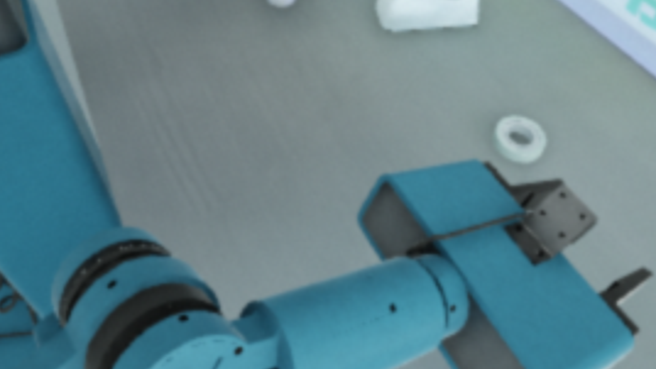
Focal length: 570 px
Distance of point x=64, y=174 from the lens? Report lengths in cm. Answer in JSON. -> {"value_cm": 60.8}
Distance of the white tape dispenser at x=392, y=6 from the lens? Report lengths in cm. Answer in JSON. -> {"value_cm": 61.8}
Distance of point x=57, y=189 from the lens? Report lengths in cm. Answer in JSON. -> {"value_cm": 62.0}
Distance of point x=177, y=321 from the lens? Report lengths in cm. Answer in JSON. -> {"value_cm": 22.8}
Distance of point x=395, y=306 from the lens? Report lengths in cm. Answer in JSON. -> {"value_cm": 27.2}
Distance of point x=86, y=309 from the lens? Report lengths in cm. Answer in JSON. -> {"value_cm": 24.5}
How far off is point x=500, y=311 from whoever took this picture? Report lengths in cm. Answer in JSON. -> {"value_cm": 29.4}
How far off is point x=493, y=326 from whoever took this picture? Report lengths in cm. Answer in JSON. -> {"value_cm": 29.2}
